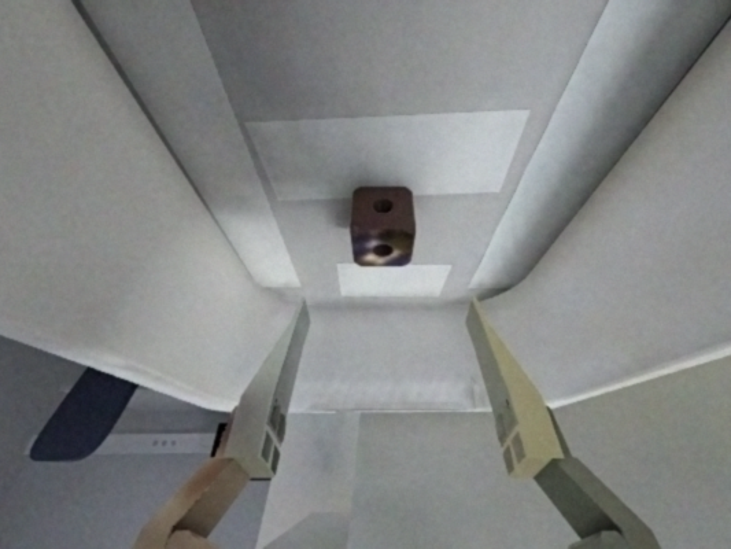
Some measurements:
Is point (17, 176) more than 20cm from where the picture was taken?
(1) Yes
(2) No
2

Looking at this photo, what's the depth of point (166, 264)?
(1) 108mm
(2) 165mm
2

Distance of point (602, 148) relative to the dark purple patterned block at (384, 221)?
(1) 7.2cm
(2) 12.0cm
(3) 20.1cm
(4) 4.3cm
2

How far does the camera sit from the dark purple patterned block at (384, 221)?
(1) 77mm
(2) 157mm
2

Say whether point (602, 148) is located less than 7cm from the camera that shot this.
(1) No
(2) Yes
1

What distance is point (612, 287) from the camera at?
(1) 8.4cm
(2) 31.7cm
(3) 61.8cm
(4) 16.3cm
4

